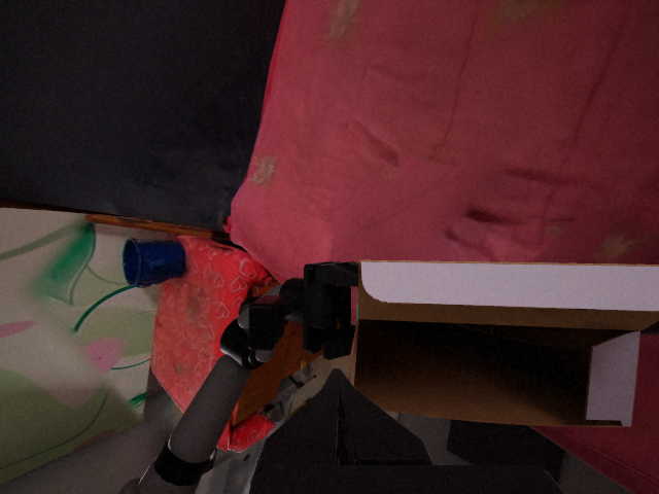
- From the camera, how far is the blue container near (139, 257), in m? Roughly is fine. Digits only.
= 0.47
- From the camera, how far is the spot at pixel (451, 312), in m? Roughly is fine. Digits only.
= 0.14
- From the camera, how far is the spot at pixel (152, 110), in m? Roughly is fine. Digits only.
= 0.46
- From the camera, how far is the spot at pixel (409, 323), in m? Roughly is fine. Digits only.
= 0.27
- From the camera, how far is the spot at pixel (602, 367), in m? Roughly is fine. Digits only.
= 0.14
